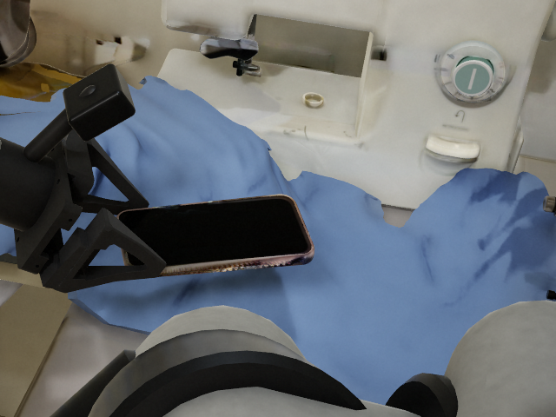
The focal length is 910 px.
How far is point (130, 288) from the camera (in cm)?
81.2
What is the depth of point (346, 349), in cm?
78.5
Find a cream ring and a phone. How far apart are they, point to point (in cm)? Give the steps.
Cream ring: pixel (314, 105), depth ≈ 100.9 cm
Phone: pixel (266, 241), depth ≈ 71.9 cm
Difference in the image plane ≈ 14.8 cm
Depth difference = 100.9 - 71.9 = 29.0 cm
Straight-line distance = √(difference in the image plane² + depth difference²) = √(14.8² + 29.0²) = 32.6 cm
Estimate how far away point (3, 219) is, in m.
0.630
